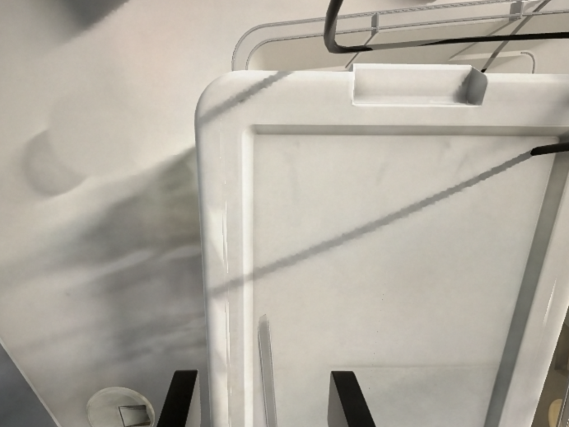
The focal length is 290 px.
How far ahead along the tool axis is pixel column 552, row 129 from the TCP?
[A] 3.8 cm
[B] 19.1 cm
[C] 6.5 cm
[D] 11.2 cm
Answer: [C] 6.5 cm
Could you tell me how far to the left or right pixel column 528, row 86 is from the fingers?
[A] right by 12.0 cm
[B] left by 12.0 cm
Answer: [A] right by 12.0 cm
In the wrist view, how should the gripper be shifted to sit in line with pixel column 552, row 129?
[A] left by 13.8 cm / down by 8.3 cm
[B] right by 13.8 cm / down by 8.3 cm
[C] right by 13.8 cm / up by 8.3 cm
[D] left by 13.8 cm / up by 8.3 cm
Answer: [C] right by 13.8 cm / up by 8.3 cm
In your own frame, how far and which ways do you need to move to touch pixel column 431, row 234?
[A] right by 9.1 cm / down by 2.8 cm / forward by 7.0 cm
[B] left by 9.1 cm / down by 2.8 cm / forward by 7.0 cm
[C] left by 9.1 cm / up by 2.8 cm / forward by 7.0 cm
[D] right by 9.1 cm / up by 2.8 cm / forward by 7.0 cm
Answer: [D] right by 9.1 cm / up by 2.8 cm / forward by 7.0 cm
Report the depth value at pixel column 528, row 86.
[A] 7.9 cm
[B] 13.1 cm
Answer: [B] 13.1 cm
